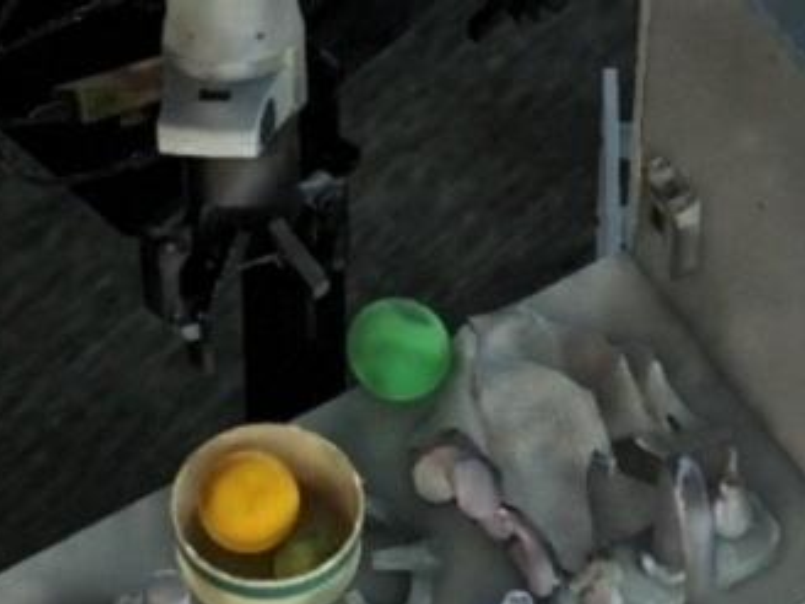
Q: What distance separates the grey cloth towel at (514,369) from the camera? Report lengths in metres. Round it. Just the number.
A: 3.8
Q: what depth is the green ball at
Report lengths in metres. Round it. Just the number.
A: 3.8
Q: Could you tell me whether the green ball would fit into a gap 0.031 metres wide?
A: Nope.
